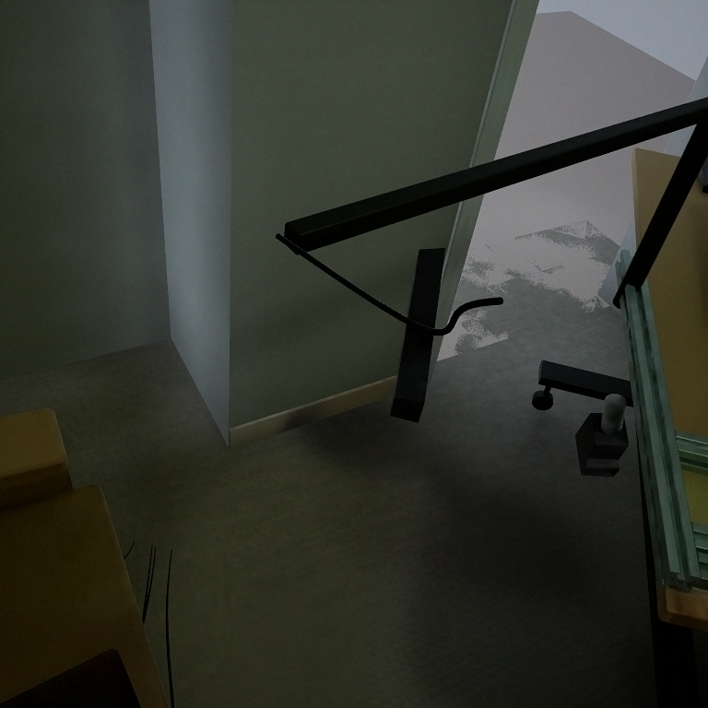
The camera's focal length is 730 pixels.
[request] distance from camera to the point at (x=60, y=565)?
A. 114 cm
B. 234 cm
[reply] A. 114 cm
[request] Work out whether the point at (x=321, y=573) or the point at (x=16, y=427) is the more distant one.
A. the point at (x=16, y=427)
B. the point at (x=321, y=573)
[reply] B. the point at (x=321, y=573)
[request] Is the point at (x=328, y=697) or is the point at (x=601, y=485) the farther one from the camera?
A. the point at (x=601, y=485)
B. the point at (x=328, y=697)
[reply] A. the point at (x=601, y=485)
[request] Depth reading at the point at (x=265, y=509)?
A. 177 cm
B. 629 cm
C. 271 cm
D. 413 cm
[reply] A. 177 cm
